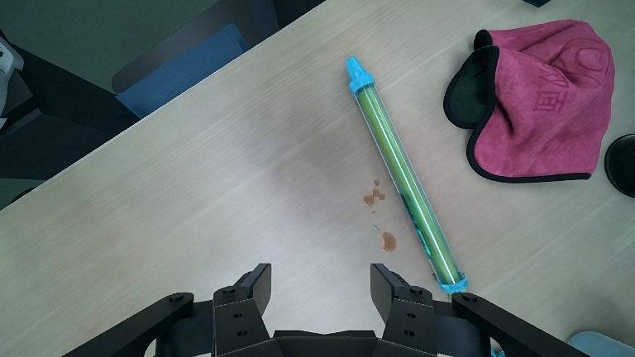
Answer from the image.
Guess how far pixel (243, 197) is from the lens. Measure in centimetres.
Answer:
26.9 centimetres.
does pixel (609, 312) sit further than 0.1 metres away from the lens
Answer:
Yep.
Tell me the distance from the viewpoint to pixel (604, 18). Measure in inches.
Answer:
11.3 inches.
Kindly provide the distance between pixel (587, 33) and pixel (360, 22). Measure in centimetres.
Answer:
24.3 centimetres.
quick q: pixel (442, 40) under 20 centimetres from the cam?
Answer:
Nope.
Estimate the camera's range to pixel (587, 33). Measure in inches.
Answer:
8.8 inches.
